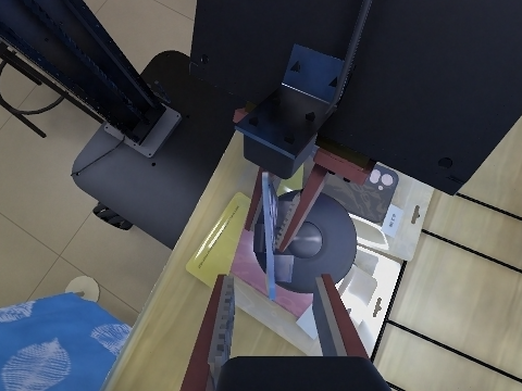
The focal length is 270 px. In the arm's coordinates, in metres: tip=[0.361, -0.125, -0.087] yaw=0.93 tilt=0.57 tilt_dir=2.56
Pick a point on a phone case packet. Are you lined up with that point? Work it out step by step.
Phone case packet: at (372, 262)
Going straight down, the gripper lands at: (273, 289)
Error right in the picture ≈ 0.125 m
Error up in the picture ≈ 0.002 m
Picture right, in the arm's axes = (cos(yaw), sin(yaw)) = (cos(0.93), sin(0.93)) = (0.598, 0.802)
Picture up, in the arm's axes = (-sin(yaw), cos(yaw)) = (-0.802, 0.598)
Move = error right × picture right + error up × picture up = 0.125 × (0.598, 0.802) + 0.002 × (-0.802, 0.598) = (0.073, 0.101) m
Goal = tip + move = (0.361, -0.125) + (0.073, 0.101) = (0.434, -0.024) m
Length of the move = √(0.073² + 0.101²) = 0.125 m
Lined up (within 0.02 m)? 0.125 ≥ 0.02, so no
